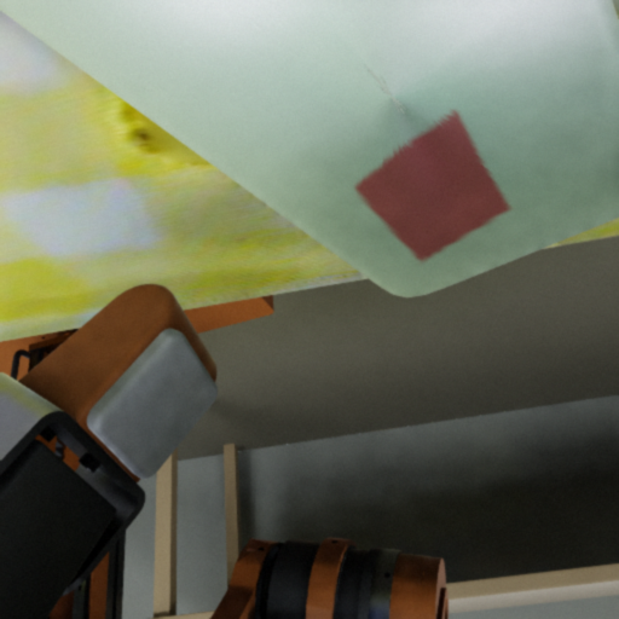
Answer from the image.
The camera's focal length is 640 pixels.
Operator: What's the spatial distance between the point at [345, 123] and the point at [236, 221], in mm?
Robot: roughly 53 mm
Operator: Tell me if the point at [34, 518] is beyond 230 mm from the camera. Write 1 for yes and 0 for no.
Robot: 0
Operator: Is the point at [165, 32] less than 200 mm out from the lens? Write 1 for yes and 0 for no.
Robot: 1
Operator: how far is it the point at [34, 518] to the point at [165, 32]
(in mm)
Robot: It comes to 84 mm.
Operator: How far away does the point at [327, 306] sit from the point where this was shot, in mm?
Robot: Its depth is about 1752 mm.
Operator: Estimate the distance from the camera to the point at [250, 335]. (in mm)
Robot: I'd say 1863 mm.
